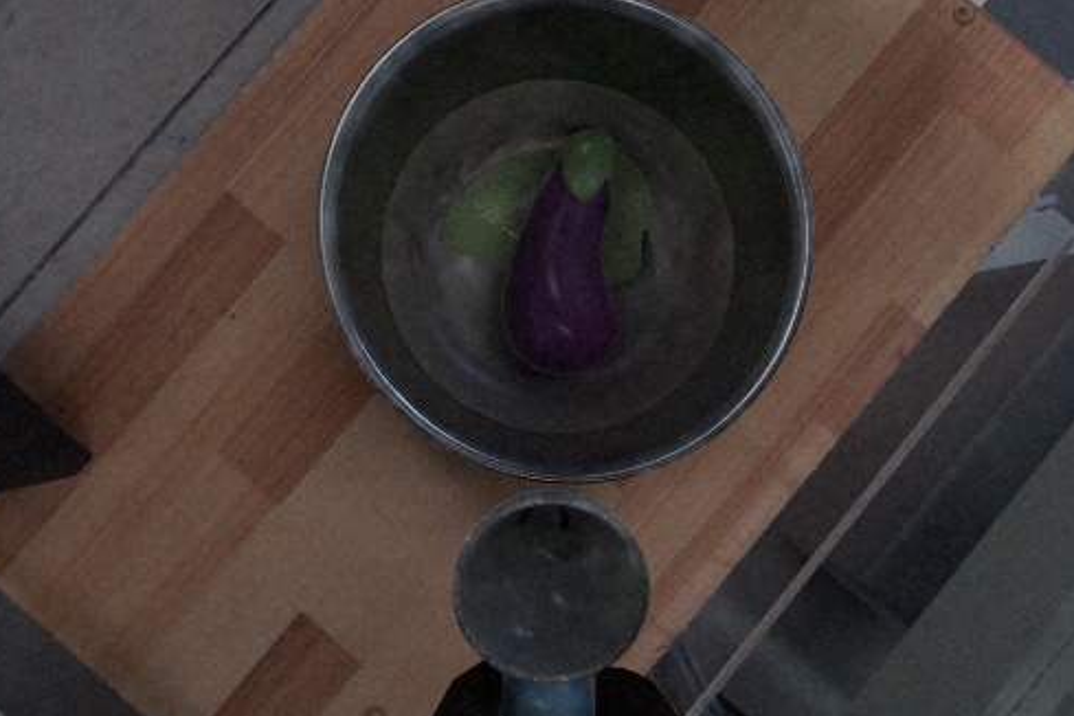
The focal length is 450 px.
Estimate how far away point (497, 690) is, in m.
0.087
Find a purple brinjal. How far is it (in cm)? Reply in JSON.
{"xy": [565, 262], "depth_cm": 13.3}
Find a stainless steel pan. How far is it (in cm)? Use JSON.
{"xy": [638, 75], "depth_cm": 12.6}
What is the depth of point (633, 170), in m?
0.152
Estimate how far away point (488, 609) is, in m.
0.091
